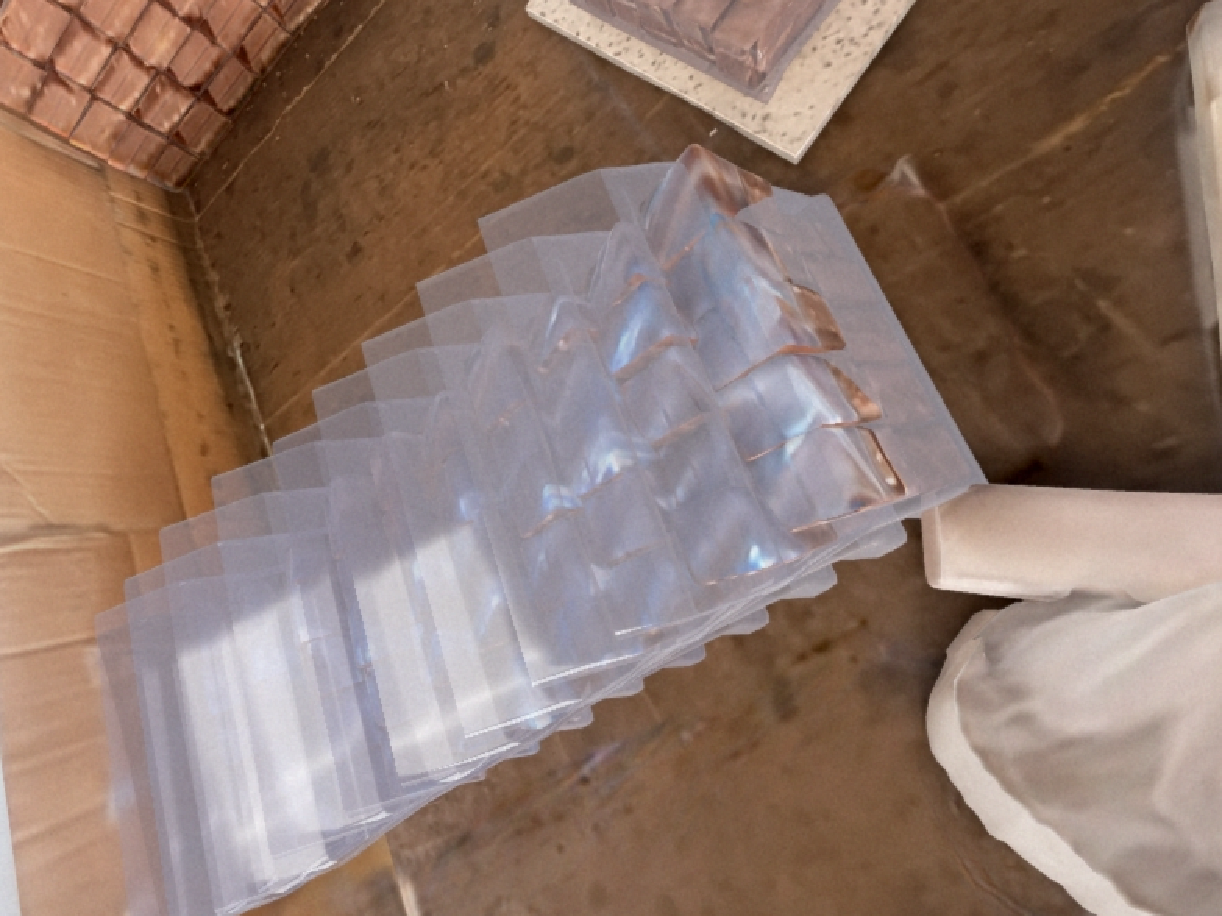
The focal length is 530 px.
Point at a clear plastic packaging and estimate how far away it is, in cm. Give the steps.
Pixel: (664, 320)
Edge pixels: (663, 162), (806, 572)
Span in the image = sqrt((806 - 663)^2 + (572 - 162)^2) = 434 px
True span: about 16.2 cm
Depth = focal length * true span / span in the image = 530 * 16.2 / 434 = 19.8 cm
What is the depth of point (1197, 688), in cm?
16.5
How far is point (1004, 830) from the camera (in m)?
0.212
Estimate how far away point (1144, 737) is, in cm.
17.9
